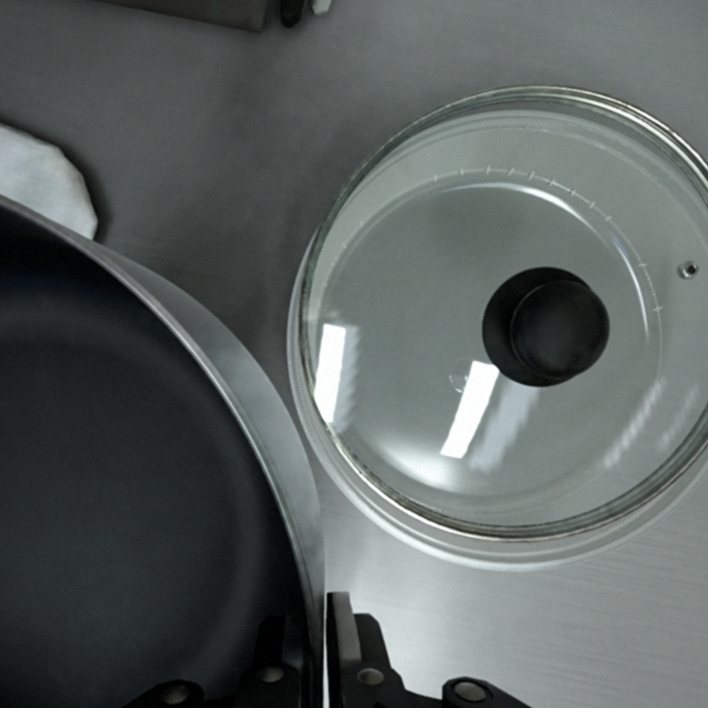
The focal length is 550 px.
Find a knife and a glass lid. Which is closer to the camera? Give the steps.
Knife: at (291, 1), depth: about 34.4 cm
Glass lid: at (484, 264), depth: about 27.3 cm
Comparison: 27.3 < 34.4
Answer: glass lid
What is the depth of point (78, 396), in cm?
23.2
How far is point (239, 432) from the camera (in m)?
0.22
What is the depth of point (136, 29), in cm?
35.9
